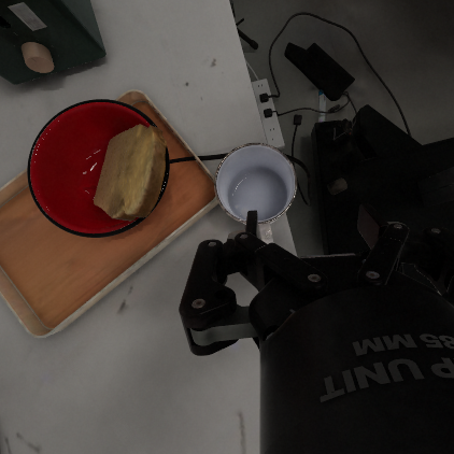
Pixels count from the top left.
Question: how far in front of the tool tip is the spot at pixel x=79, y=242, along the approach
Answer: 10.5 centimeters

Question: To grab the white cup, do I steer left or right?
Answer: left

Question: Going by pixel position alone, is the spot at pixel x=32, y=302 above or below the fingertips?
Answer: below

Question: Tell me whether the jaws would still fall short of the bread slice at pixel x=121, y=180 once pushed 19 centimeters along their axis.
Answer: no

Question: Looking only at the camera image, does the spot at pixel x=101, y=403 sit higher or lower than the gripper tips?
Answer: lower

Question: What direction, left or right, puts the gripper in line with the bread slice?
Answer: left

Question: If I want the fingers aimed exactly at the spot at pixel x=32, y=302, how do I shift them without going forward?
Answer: 33.7 centimeters to the left, 15.7 centimeters down

